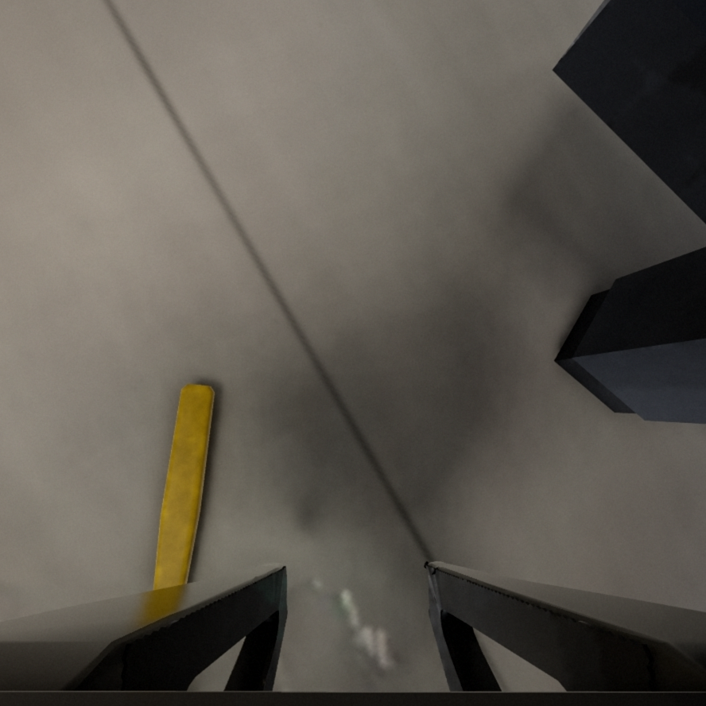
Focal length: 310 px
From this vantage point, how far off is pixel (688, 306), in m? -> It's roughly 0.105 m from the lens.
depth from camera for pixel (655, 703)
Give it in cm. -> 1.8 cm, roughly.
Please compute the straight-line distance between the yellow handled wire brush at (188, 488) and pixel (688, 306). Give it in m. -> Estimated: 0.170 m.
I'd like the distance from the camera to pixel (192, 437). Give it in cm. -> 9.8 cm.
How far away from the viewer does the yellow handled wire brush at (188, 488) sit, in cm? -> About 9.5 cm.
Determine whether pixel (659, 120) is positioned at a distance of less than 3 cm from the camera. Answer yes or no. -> no
